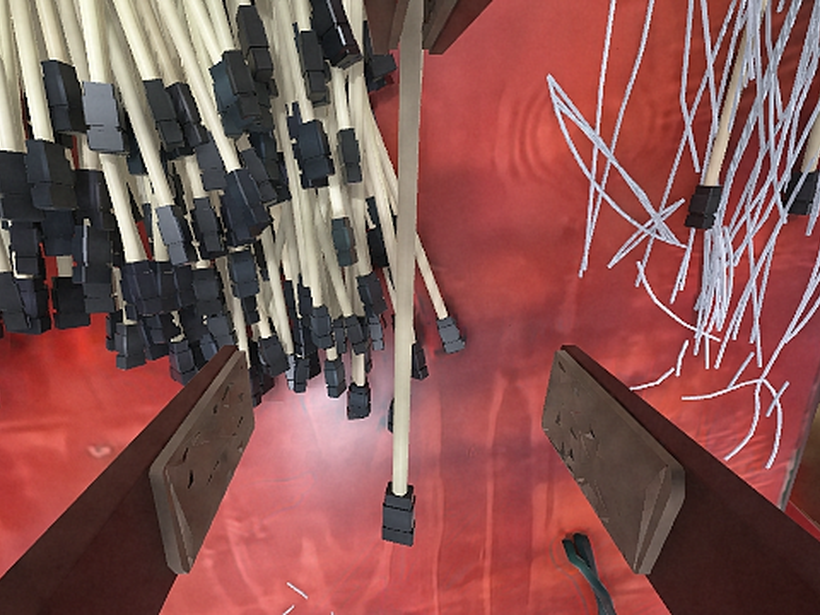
how far to strafe and how far to raise or lower to aim at the dark green strip at [590, 569]
Round it. Reply in plain English. -> Move the gripper 6 inches to the right and 9 inches down.
What's the hand-relative offset to the cream rod at [817, 127]? Round it. Reply in plain English. -> 8 inches to the right, 3 inches up and 4 inches forward, gripper frame.
Does pixel [277, 101] lie closer than 12 inches to the tips of the claw? -> yes
What lateral offset separates pixel [89, 269] from the gripper's fingertips? Round it. Reply in plain English. -> Roughly 4 inches to the left for pixel [89, 269].
How big a vertical shift, in the end effector's frame, aims the gripper at pixel [482, 588]? Round it. Reply in plain English. -> Around 10 inches down, I think.
Teleop question: on the wrist feed, do I drive up or down to aim at pixel [89, 269]? Reply in plain English. -> Needs to go up.
How far do the fingertips need to slide left or right to match up with pixel [482, 588]? Round it. Reply in plain English. -> Something like 3 inches to the right.
